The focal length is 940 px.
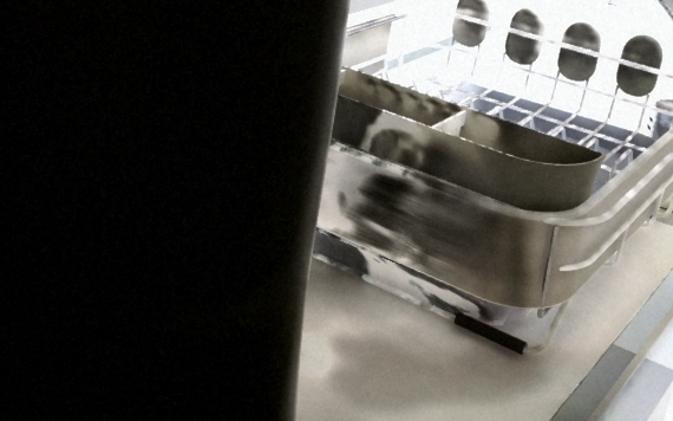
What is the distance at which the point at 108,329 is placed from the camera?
33.3 centimetres

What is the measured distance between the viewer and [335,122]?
2.062 feet

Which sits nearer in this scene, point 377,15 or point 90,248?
point 90,248

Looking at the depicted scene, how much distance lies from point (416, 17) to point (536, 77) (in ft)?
0.898

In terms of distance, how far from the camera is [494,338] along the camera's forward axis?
635 mm

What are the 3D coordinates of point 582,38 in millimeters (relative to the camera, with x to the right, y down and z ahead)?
(238, -166, 893)

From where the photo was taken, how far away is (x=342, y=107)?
61.9cm

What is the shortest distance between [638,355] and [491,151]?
0.150 m

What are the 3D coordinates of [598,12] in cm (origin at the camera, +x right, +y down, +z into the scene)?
(40.3, -30.4, 142.2)

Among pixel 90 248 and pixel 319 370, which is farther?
pixel 319 370

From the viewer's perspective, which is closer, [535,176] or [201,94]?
[201,94]

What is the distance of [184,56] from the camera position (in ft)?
0.975

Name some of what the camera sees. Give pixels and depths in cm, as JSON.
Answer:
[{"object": "dish rack", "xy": [386, 209], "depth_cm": 60.7}]

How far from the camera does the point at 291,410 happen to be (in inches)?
16.61

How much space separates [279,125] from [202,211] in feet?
0.133

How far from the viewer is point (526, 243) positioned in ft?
1.840

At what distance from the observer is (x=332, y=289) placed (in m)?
0.682

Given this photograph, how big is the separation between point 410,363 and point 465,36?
45.6 cm
